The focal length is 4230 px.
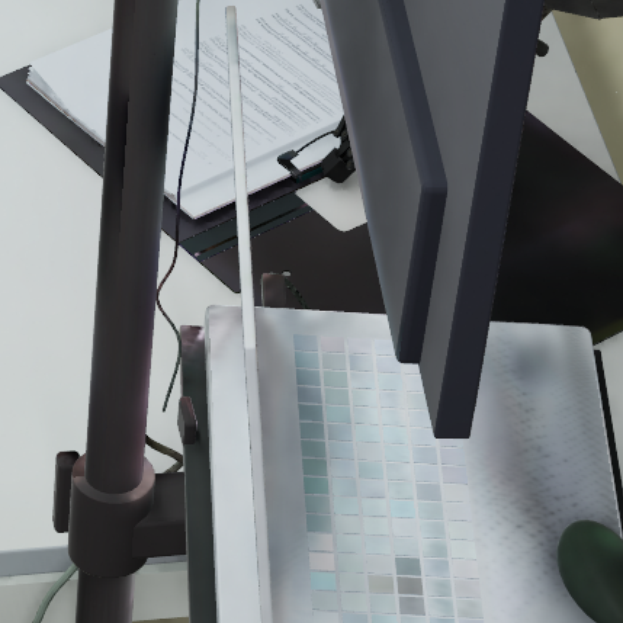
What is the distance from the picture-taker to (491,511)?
108.62 inches

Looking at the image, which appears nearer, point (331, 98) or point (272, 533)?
point (272, 533)

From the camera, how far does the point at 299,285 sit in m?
3.12

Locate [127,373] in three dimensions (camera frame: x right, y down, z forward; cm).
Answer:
(-11.6, 3.9, 266.4)

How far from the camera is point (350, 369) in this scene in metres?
2.85

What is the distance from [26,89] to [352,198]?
0.898ft

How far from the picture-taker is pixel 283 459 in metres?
2.77

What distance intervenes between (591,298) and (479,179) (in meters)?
0.91

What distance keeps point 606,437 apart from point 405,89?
515 mm

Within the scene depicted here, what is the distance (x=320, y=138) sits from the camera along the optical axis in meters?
3.24

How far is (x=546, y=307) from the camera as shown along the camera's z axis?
312.7 cm

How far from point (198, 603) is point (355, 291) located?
0.50 metres

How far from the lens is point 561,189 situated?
3234 mm

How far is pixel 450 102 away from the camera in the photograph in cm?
230.8

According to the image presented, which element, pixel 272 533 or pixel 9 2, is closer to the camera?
pixel 272 533

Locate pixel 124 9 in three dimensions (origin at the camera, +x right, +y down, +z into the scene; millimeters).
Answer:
(-110, -177, 2484)
